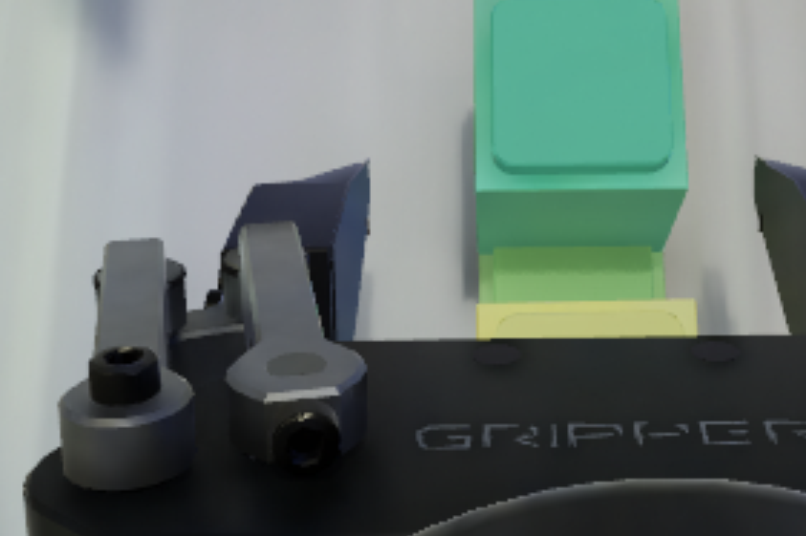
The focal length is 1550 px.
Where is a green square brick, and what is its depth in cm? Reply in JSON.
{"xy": [563, 81], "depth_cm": 22.9}
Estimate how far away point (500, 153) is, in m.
0.23
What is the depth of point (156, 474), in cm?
11.6
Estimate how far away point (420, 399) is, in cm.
13.2
